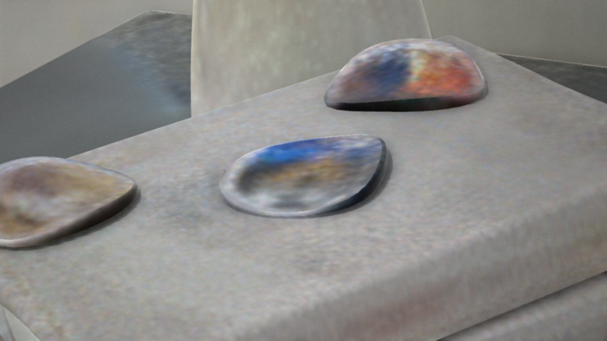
Taking depth into account, the spot at (508, 299) and the colourful rounded ornament at (430, 61) are 13 cm apart.
The small shell ornament at (74, 189) is at a depth of 52 cm.
Checking the spot at (265, 325) against the spot at (216, 192), the farther from the camera turns out to be the spot at (216, 192).
The 3D distance between the spot at (584, 202) and the small rounded ornament at (306, 171) comes to 10 cm.
